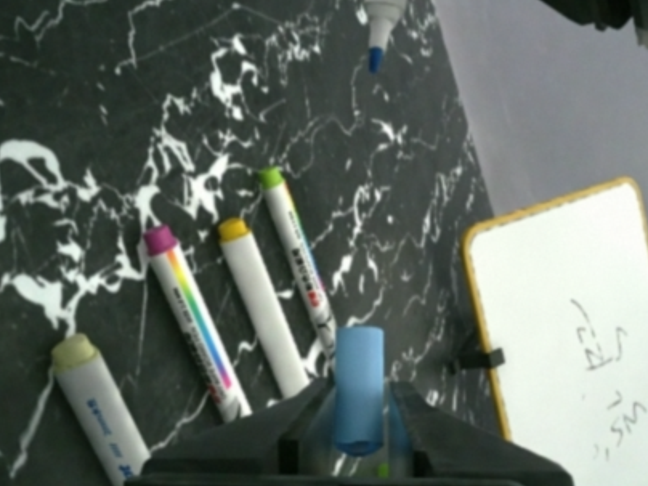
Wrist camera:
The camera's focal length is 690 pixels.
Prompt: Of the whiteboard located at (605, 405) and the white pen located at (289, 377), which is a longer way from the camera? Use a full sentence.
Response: Of the whiteboard located at (605, 405) and the white pen located at (289, 377), the one with the larger depth is the whiteboard.

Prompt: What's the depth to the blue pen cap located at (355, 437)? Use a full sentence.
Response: From the lens, the blue pen cap located at (355, 437) is about 163 mm away.

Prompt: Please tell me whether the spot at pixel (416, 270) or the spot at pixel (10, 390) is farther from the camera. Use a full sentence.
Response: Checking the spot at pixel (416, 270) against the spot at pixel (10, 390), the farther from the camera turns out to be the spot at pixel (416, 270).

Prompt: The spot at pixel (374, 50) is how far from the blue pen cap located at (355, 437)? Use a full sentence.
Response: The distance separating the blue pen cap located at (355, 437) and the spot at pixel (374, 50) is roughly 107 mm.

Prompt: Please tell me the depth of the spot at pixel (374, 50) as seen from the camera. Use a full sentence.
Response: The camera sees the spot at pixel (374, 50) at a depth of 197 mm.

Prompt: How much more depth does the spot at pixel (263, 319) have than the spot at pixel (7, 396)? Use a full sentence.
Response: Relative to the camera, the spot at pixel (263, 319) is deeper than the spot at pixel (7, 396) by 97 mm.

